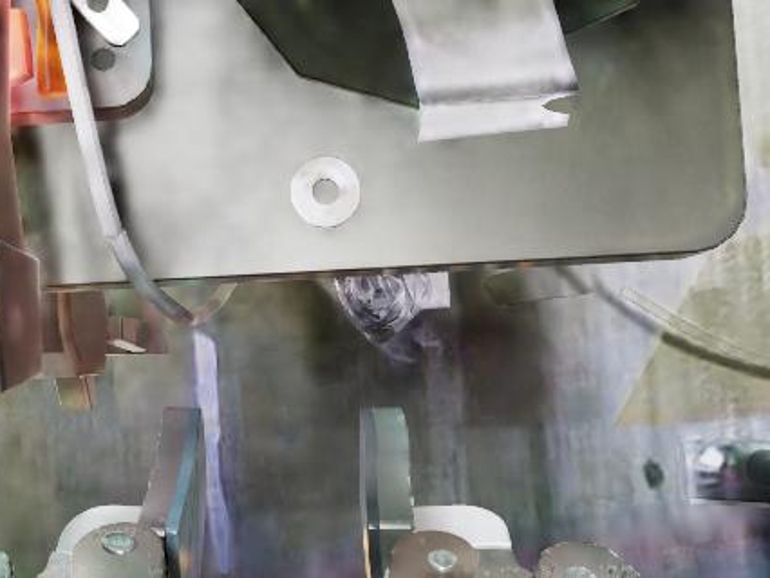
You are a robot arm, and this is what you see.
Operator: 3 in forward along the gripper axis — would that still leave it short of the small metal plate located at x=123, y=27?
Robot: Yes
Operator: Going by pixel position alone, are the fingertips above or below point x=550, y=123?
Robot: Below
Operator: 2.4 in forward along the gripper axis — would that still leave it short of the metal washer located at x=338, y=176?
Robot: Yes
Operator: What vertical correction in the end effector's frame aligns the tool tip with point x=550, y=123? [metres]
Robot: 0.031 up
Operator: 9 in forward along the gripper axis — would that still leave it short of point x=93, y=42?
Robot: No
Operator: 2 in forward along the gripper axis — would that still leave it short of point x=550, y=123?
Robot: Yes
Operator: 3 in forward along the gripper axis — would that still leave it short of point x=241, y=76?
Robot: Yes
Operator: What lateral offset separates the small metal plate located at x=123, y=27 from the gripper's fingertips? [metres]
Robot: 0.043 left
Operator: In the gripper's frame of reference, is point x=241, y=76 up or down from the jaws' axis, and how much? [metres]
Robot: 0.041 up
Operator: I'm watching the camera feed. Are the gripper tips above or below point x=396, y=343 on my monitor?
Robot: Below
